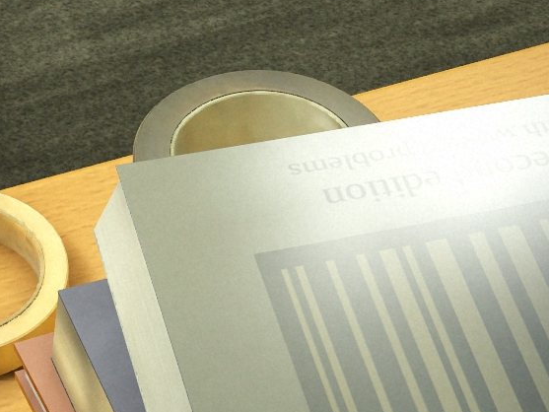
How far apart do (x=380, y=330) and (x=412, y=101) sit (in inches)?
17.64

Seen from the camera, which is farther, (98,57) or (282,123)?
(98,57)

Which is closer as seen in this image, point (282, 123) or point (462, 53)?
point (282, 123)

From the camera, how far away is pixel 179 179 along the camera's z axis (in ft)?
2.099

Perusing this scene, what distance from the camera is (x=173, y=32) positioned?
259.7 cm

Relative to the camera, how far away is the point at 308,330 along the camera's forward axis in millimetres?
599

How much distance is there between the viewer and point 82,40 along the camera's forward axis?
2.575 m

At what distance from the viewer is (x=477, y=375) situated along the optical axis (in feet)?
1.941

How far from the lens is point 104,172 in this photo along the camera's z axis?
991 millimetres

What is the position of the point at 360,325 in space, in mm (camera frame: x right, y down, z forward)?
(23, 33, 602)

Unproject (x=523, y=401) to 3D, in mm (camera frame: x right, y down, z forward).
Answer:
(66, 52, 586)

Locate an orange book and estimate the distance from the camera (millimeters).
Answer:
(48, 404), 697 millimeters

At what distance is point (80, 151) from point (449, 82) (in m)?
1.415

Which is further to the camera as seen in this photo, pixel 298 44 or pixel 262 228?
pixel 298 44

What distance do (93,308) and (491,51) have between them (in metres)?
1.954

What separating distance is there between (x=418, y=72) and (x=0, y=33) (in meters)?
0.490

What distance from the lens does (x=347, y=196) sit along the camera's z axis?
0.640 metres

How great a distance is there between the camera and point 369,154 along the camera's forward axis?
2.146 ft
